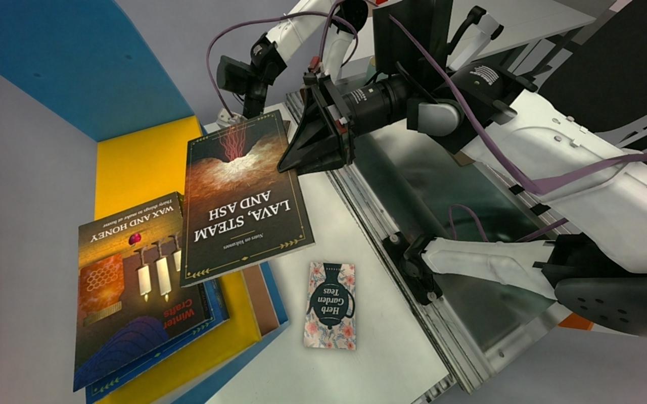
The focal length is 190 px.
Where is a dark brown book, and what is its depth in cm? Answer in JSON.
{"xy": [235, 202], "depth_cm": 22.2}
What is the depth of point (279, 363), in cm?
45.9
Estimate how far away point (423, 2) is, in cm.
16.5
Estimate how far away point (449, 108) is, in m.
0.177
